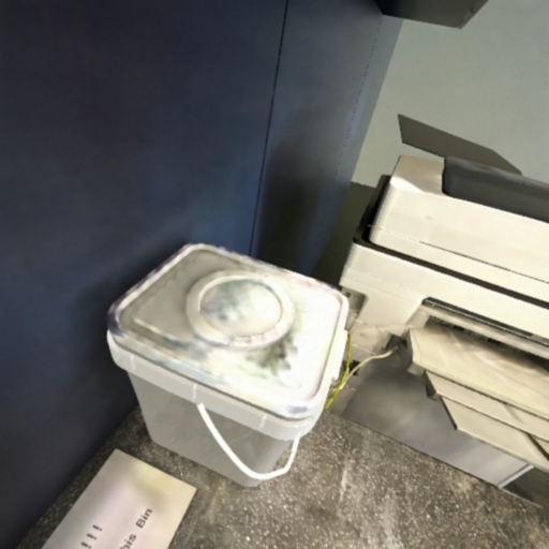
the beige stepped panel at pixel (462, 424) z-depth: 49.1 cm
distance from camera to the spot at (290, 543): 38.6 cm
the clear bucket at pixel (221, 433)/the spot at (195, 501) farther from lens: the spot at (195, 501)
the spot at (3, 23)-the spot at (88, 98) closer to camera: the spot at (3, 23)
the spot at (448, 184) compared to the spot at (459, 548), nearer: the spot at (459, 548)
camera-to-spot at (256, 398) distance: 26.4 cm
